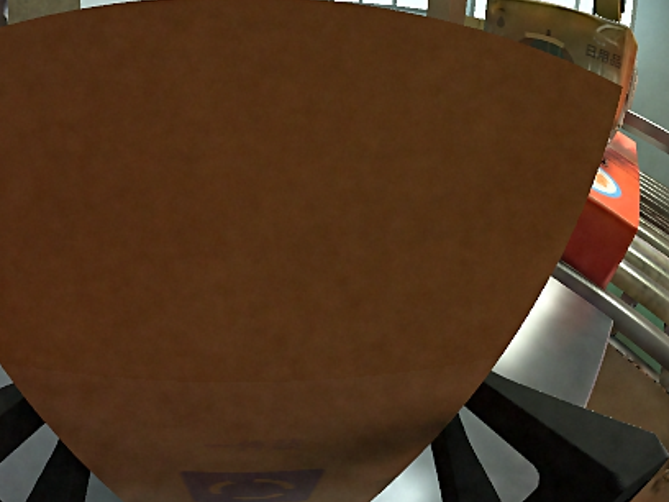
(1) Along the viewing direction, how far away is the brown cardboard box seen at (287,324), in inches?
Solution: 1.6
(2) Along the viewing direction, how far away is point (496,460), in inches?
Solution: 5.5
(3) Along the viewing direction, how far away is point (41,258), in inches?
Solution: 1.2
(4) Along the viewing direction, how far away is point (491,392), in inches?
Solution: 3.0
(5) Along the viewing direction, how far away is point (117,458), in inches?
Solution: 2.4
(6) Along the viewing direction, how far away is point (622,410), in inches?
Solution: 10.3
(7) Along the viewing direction, how far away is point (151,199), in inches?
Solution: 1.1
(8) what depth is point (166,77) at
(in inches)
Solution: 0.9
